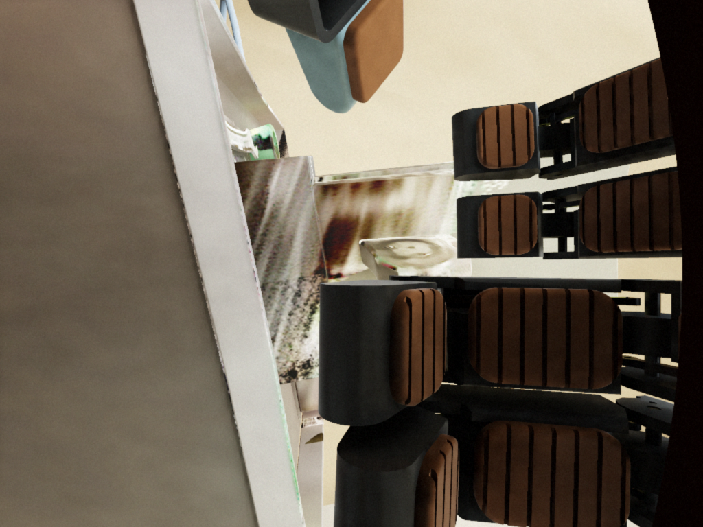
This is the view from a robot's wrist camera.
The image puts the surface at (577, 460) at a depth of 6 cm.
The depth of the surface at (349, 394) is 5 cm.
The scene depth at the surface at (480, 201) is 11 cm.
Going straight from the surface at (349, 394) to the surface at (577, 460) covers 4 cm.
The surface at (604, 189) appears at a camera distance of 9 cm.
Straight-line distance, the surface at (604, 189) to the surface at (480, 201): 3 cm.
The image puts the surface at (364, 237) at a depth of 22 cm.
